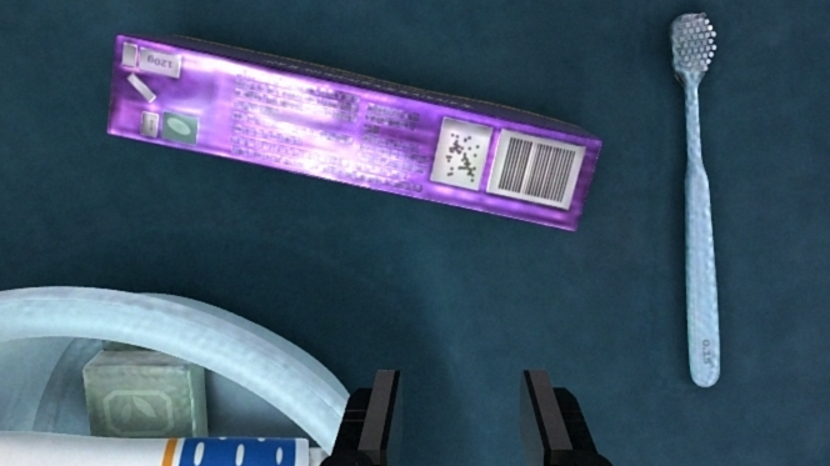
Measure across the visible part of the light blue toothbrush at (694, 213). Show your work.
Real size ≈ 18.1 cm
Endpoints: (692, 13), (696, 384)
Size in pixels = √((696 − 692)² + (384 − 13)²) = 371 px
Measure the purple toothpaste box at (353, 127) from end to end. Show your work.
Real size ≈ 18.6 cm
Endpoints: (111, 77), (592, 178)
Size in pixels = √((592 − 111)² + (178 − 77)²) = 491 px
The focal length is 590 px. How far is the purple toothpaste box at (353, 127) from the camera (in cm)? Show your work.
Distance from the camera = focal length × real size / size in pixels = 590 × 18.6 / 491 = 22.4 cm
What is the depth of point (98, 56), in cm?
26.8
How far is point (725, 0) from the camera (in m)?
0.261
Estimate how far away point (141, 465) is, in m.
0.262
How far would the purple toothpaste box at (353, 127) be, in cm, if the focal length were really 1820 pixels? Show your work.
Distance from the camera = focal length × real size / size in pixels = 1820 × 18.6 / 491 = 68.9 cm
